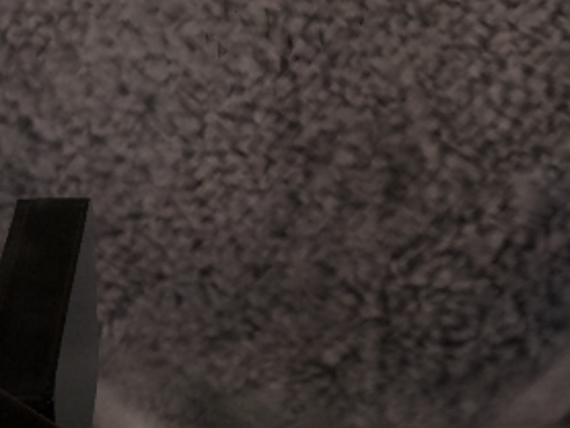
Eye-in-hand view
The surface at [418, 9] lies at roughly 9.0 inches from the camera.
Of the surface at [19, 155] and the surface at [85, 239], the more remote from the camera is the surface at [19, 155].
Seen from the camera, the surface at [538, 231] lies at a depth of 9.5 inches.
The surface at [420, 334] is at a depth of 9.9 inches.
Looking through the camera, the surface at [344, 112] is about 9.3 inches away.
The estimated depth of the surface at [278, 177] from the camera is 9.6 inches.
